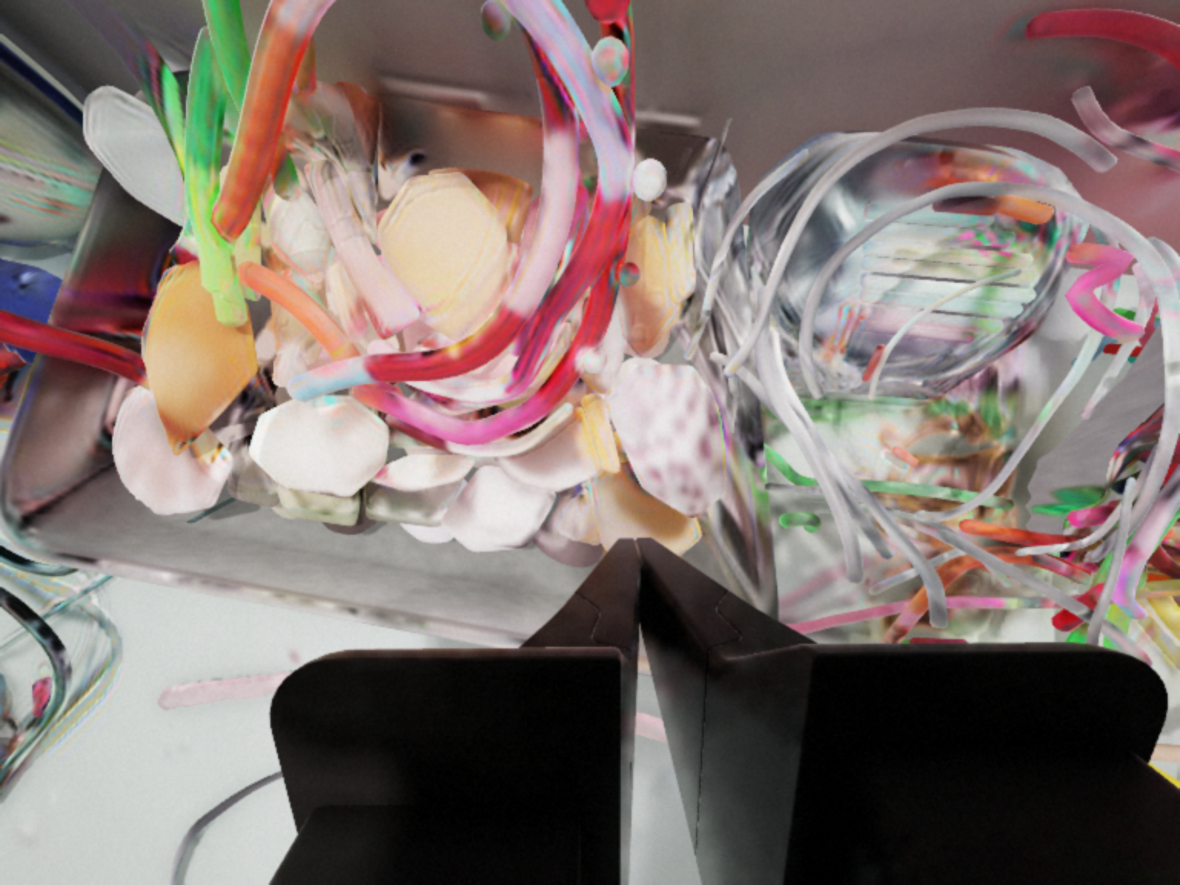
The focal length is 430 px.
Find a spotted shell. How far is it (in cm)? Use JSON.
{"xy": [675, 470], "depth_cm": 15.5}
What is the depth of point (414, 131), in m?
0.18
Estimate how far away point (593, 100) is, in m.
0.10
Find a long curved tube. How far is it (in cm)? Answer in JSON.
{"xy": [286, 63], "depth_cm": 11.0}
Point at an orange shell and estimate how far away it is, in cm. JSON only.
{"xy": [194, 351], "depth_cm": 15.2}
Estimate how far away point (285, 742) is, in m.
0.04
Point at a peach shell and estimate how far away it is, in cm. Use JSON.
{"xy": [463, 231], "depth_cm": 15.9}
